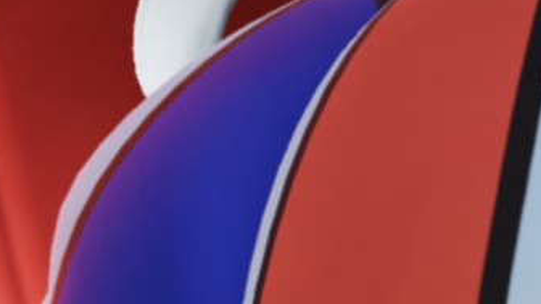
How far does the surface at (438, 177) lie from the point of view of this shot in centimetres? Digits only. Answer: 9.3
Need depth of the surface at (470, 5) from the camera. Measure in centimetres. Digits only. Answer: 10.5
Okay, the surface at (194, 126) versus the surface at (173, 2): which one's closer to the camera? Answer: surface at (194, 126)
Distance of the surface at (194, 126) relative to the surface at (438, 177) in centimetres? Digits only. Answer: 3.9
Estimate depth: the surface at (433, 156). Measure in centimetres. Digits only. Answer: 9.4
Compute the norm of the vector from the surface at (433, 156) to the surface at (295, 201). Measure in centimetres. Digits only. Answer: 1.4
Say the depth of the surface at (295, 201). Measure in centimetres. Digits only. Answer: 9.7
